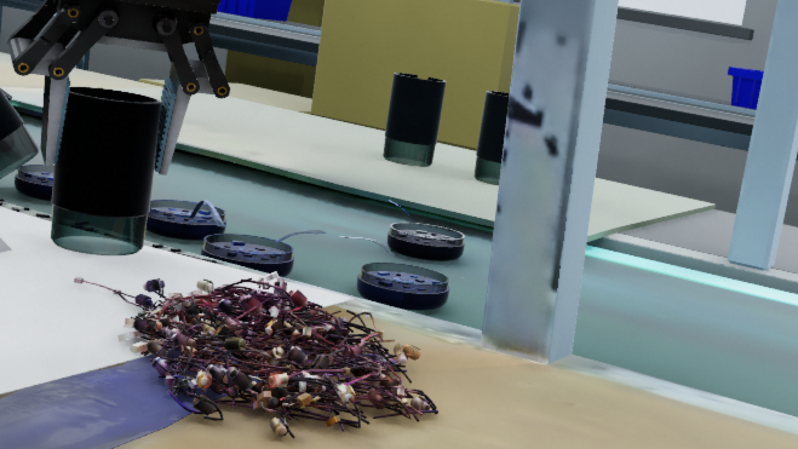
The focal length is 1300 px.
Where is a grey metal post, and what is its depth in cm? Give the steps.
Location: (529, 193)
Endpoints: (506, 126), (600, 138)
Apparent span = sqrt((600 - 506)^2 + (138 - 126)^2) = 95 px
True span ≈ 5.7 cm
Distance = focal length * true span / apparent span = 1300 * 5.7 / 95 = 78.0 cm
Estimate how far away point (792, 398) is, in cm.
84.5
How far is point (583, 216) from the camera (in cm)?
77.4
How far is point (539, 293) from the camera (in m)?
0.76
